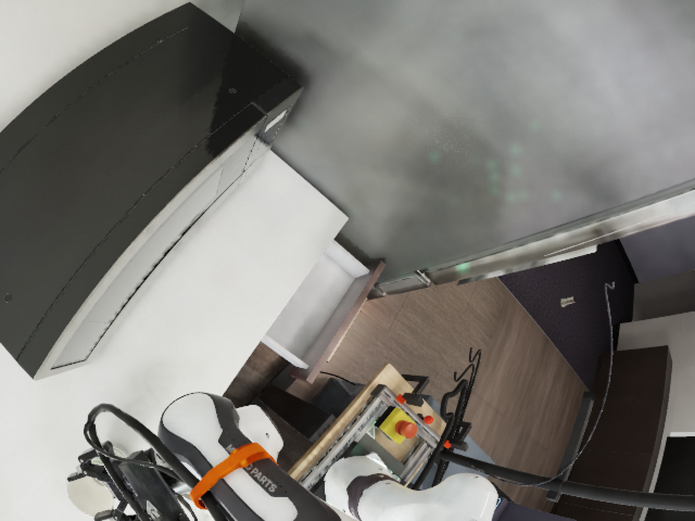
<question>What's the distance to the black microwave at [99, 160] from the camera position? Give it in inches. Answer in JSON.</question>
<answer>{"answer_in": 13.7}</answer>
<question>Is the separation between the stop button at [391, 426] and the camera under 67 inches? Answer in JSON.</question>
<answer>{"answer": true}</answer>
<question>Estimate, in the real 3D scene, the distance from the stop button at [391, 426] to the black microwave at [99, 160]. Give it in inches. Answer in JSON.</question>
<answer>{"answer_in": 30.6}</answer>
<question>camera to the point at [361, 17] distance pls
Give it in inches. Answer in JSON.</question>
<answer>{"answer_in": 16.4}</answer>
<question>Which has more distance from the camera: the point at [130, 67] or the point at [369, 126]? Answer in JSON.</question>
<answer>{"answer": "point at [369, 126]"}</answer>
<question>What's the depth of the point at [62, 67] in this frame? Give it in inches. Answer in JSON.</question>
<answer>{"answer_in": 13.8}</answer>
